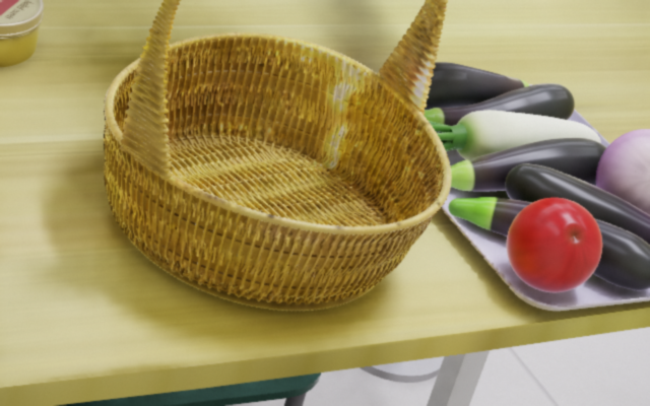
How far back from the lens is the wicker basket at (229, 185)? 4.6 ft
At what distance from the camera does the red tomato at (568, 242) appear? 4.4 ft
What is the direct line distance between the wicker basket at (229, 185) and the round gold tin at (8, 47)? 0.7 ft
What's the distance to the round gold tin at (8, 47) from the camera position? 4.8 ft
